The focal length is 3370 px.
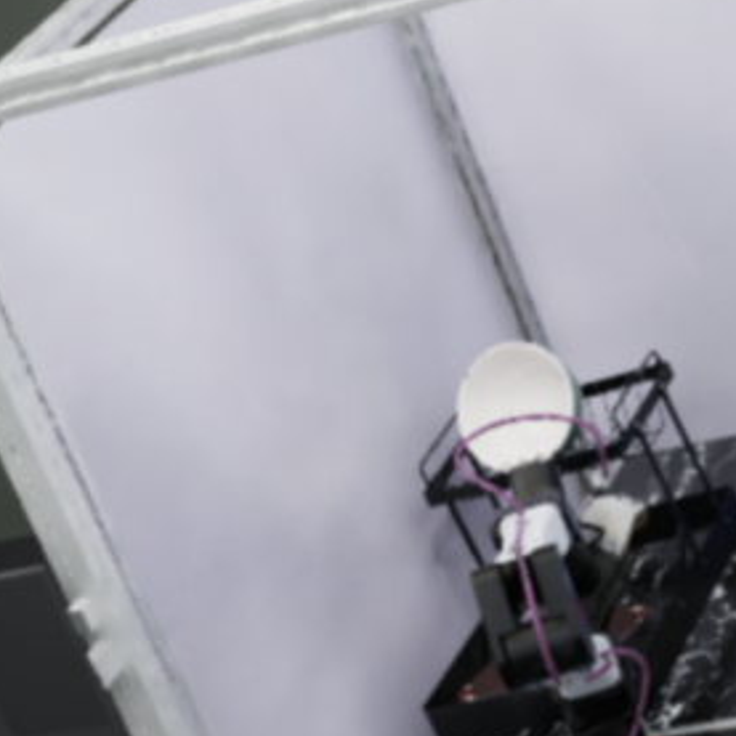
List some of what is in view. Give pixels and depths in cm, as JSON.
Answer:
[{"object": "black rack", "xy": [705, 506], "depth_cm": 402.9}]

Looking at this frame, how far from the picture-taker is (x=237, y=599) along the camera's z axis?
3.596 metres

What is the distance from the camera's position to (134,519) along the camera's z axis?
344.9 cm

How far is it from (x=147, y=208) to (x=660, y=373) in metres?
0.698

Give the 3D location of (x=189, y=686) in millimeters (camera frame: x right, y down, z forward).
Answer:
(-183, 328, 3482)

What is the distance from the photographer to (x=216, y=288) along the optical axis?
144.73 inches

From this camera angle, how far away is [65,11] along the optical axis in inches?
138.82

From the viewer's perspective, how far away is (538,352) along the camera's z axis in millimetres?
3948

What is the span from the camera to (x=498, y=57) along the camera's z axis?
13.681ft

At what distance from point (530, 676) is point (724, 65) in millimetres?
1049

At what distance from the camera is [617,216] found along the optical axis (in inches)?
166.21

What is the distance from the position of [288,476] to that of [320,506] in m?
0.070

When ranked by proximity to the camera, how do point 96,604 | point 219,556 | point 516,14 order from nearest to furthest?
point 96,604
point 219,556
point 516,14

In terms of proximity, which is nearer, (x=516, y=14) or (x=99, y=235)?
(x=99, y=235)

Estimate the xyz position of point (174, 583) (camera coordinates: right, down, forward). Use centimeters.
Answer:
(-20.0, 22.2, 349.2)

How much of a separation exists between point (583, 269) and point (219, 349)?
761mm

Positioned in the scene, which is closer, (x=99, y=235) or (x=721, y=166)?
(x=99, y=235)

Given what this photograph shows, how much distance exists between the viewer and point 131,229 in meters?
3.546
